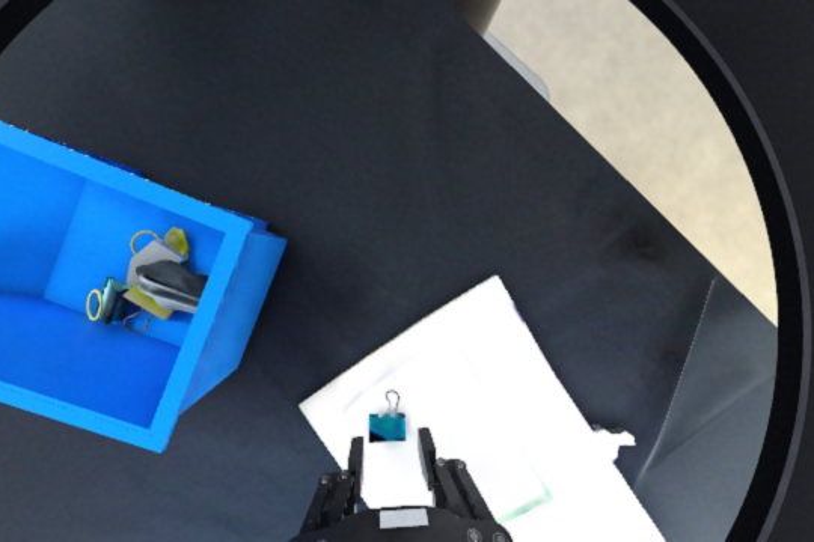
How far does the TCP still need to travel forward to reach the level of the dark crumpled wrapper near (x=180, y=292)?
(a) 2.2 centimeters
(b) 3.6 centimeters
a
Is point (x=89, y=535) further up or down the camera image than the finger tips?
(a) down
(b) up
a
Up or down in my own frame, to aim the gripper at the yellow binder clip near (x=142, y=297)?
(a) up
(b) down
a
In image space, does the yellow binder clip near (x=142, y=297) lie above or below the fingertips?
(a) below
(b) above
b
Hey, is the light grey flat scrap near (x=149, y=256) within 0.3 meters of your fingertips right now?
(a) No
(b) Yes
b
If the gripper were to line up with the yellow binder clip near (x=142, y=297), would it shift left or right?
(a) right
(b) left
b
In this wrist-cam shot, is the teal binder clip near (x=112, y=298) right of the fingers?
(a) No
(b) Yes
a
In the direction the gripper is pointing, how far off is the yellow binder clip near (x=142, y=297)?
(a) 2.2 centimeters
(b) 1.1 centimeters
a
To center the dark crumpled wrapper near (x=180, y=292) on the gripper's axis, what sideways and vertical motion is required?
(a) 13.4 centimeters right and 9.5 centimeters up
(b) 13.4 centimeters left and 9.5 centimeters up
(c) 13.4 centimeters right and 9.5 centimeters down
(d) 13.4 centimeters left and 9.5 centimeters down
b
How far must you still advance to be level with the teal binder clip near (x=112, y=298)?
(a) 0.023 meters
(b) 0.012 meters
a
